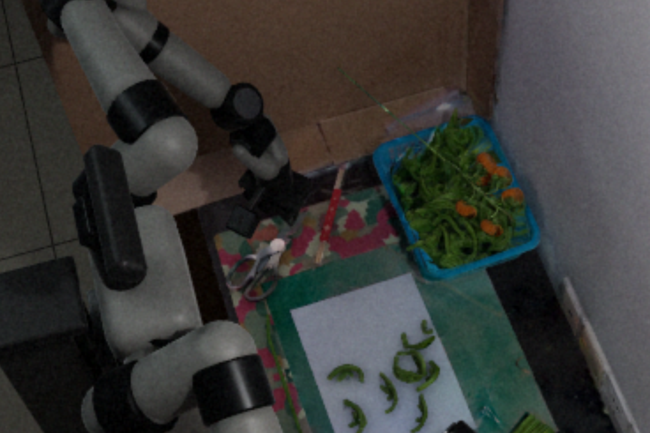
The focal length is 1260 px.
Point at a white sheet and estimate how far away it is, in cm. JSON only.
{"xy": [327, 327], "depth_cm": 206.3}
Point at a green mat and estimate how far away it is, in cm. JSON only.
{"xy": [509, 375], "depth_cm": 199.6}
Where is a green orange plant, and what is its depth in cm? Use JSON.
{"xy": [511, 200], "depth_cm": 201.3}
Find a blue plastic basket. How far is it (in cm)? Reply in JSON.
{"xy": [385, 154], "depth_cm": 215.1}
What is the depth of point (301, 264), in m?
2.12
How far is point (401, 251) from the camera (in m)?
2.12
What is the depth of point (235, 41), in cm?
200.9
